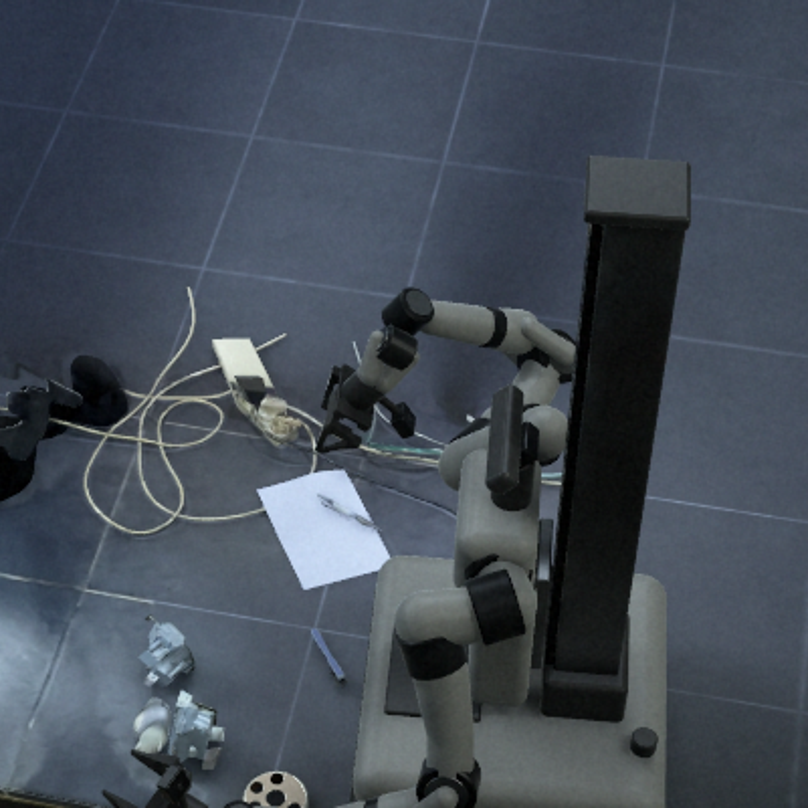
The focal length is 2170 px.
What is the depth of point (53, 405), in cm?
400.1
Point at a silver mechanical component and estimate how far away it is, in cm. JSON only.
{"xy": [194, 740], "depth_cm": 350.0}
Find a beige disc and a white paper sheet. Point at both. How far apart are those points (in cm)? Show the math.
Beige disc: at (295, 784), depth: about 346.9 cm
White paper sheet: at (322, 534), depth: about 385.4 cm
Offset across the image: about 38.0 cm
Depth offset = 385.4 - 346.9 = 38.5 cm
Total distance = sqrt(offset across the image^2 + depth offset^2) = sqrt(38.0^2 + 38.5^2) = 54.1 cm
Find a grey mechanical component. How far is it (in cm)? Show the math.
Position in the image: (168, 651)
Edge pixels: (157, 620), (171, 682)
Apparent size = sqrt((171 - 157)^2 + (682 - 620)^2) = 64 px
Physical size: about 10.6 cm
Distance from the camera = focal length * physical size / apparent size = 2170 * 10.6 / 64 = 359.4 cm
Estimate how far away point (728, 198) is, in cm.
443.8
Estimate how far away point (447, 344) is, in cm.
417.0
